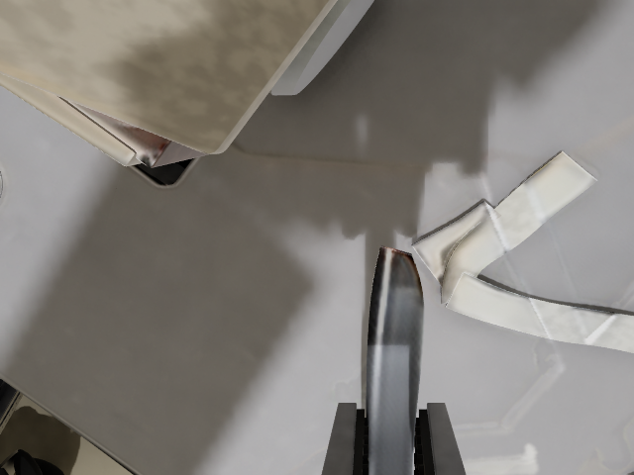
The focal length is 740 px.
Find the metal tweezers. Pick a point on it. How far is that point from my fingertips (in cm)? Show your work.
Where the fingertips would meet: pixel (391, 449), depth ≈ 17.9 cm
Metal tweezers: pixel (395, 419), depth ≈ 17.4 cm
Forward = object depth − fingertip depth = 17.4 − 17.9 = -0.5 cm
Right of the fingertips ≈ 0.1 cm
Down from the fingertips ≈ -0.9 cm
Distance = √(forward² + right² + down²) = √((-0.5)² + 0.1² + (-0.9)²) = 1.0 cm
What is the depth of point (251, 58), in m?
0.155
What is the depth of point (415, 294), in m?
0.167
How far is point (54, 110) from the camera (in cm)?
17.0
